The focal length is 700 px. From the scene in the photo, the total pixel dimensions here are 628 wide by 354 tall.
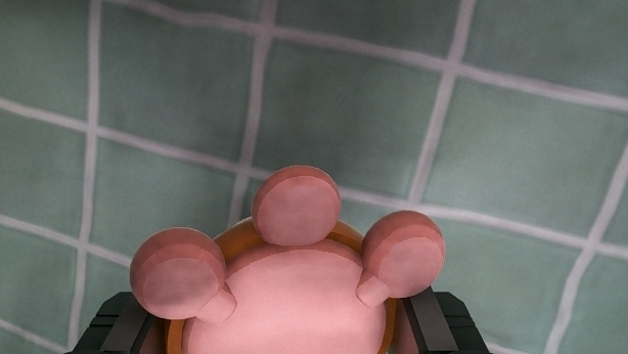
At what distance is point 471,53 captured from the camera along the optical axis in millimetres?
172

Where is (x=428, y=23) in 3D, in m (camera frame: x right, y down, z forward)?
(0.028, -0.037, 0.171)

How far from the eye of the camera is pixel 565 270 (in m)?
0.189

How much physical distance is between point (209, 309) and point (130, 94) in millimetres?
91

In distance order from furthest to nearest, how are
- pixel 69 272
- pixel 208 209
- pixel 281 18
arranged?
pixel 69 272 > pixel 208 209 > pixel 281 18

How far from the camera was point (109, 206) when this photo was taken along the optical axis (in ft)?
0.678

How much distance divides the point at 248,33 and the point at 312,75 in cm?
2.0

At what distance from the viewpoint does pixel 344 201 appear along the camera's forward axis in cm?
19.0

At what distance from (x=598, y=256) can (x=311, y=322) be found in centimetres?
9.6

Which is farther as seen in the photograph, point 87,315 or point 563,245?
point 87,315

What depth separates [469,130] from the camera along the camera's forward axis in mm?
178

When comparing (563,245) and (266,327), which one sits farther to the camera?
(563,245)

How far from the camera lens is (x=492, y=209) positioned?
0.186 m

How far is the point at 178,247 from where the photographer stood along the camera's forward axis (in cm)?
11.5

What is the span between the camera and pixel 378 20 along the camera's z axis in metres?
0.173

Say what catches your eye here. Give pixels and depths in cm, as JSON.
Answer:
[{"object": "turtle toy", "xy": [307, 338], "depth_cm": 12.9}]

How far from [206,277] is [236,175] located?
0.256ft

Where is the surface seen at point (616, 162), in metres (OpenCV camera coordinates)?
(0.075, -0.004, 0.175)
